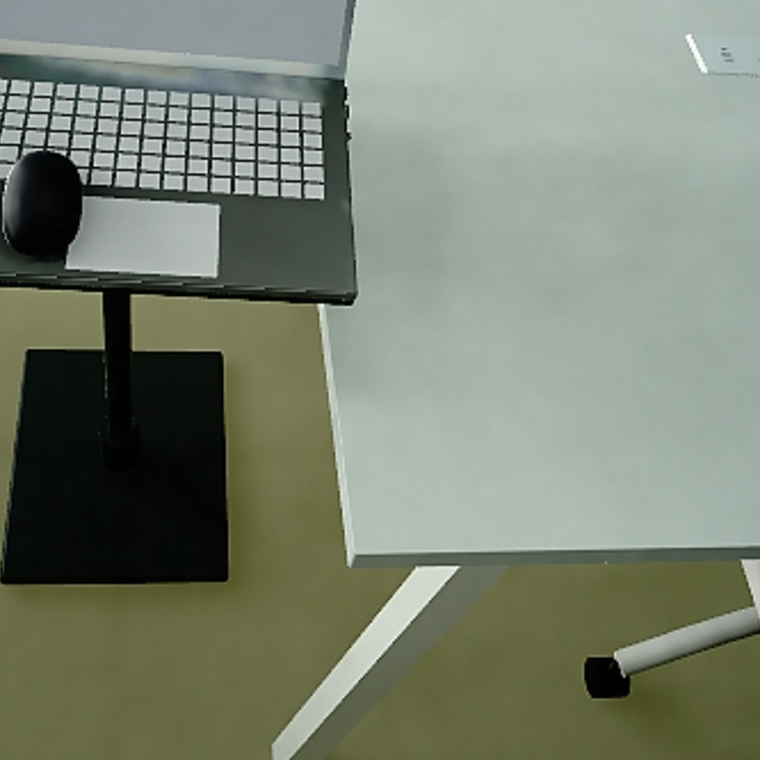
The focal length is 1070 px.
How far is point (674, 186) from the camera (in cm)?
107.0
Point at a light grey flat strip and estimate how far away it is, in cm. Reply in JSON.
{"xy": [756, 65], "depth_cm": 121.0}
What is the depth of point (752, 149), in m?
1.120
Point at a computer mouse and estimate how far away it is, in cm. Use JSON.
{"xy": [46, 204], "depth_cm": 77.0}
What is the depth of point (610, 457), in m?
0.857
